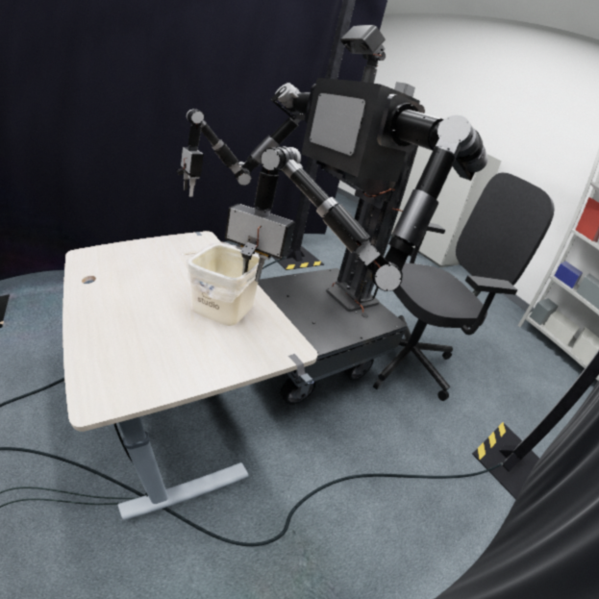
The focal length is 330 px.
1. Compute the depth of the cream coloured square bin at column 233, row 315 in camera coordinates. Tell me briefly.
Roughly 0.83 metres from the viewpoint.
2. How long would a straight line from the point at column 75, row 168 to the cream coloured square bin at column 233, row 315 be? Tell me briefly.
My estimate is 1.39 metres.
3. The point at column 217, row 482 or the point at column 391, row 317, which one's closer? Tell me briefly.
The point at column 217, row 482 is closer to the camera.
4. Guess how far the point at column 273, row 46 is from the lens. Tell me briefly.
Roughly 1.66 metres from the viewpoint.
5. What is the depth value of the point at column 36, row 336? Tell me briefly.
Around 1.34 metres.
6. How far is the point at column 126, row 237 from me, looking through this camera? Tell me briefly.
Maybe 1.85 metres.
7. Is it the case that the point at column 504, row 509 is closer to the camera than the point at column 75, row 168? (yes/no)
Yes
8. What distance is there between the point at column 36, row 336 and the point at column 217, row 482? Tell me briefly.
Somewhere around 1.24 metres.
